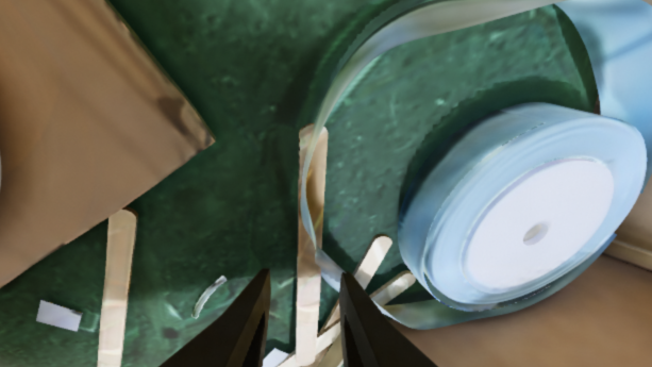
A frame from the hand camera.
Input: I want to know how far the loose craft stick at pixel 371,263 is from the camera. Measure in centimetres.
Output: 12.5 cm
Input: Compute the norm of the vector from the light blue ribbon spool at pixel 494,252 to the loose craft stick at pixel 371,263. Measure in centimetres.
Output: 4.6 cm
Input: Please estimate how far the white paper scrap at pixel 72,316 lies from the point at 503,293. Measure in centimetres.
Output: 17.9 cm
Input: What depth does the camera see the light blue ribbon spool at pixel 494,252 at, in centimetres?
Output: 11.2 cm
